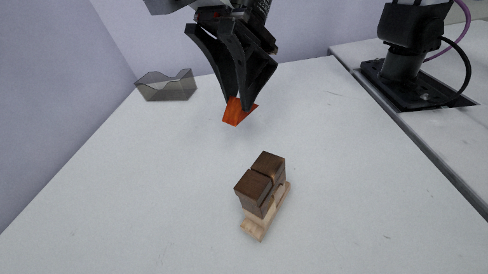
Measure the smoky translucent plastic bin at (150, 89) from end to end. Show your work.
Real span ~ 17.5 cm
Edges: (137, 88), (196, 83)
Span in pixels = sqrt((196 - 137)**2 + (88 - 83)**2) = 59 px
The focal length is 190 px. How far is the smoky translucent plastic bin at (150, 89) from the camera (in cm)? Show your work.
Depth = focal length * real span / span in pixels = 190 * 17.5 / 59 = 56.4 cm
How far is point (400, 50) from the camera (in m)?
0.357
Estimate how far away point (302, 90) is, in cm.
48.1
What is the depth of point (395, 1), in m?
0.318
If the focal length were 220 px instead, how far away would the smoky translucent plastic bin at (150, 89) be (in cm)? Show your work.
Depth = focal length * real span / span in pixels = 220 * 17.5 / 59 = 65.3 cm
